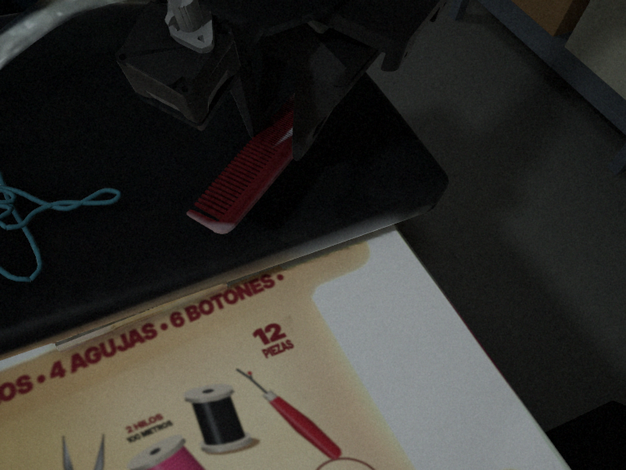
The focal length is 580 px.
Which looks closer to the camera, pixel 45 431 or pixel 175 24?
pixel 175 24

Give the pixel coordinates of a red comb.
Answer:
(224, 201)

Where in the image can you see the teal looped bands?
[56, 206]

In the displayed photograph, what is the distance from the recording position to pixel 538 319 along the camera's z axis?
144.1 cm

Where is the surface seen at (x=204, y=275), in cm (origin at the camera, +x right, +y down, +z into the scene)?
(-5.5, 2.0, 29.6)

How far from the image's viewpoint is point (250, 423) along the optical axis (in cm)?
35.1

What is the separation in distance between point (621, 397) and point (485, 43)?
4.179ft

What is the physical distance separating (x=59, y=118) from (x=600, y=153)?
181.1 cm

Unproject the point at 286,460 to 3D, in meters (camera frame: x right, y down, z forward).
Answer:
(-0.015, 0.131, 0.341)

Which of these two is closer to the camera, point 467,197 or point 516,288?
point 516,288

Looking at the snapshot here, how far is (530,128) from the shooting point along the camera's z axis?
1838 millimetres

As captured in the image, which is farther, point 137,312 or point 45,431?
point 45,431

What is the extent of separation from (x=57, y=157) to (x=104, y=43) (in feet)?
0.343

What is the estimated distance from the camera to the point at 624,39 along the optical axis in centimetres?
166.8

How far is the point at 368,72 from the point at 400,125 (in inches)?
62.41

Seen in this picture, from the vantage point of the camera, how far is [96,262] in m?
0.286

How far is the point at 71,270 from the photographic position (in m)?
0.281

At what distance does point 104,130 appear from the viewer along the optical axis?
33.6 centimetres

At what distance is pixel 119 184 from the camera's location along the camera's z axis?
315 mm
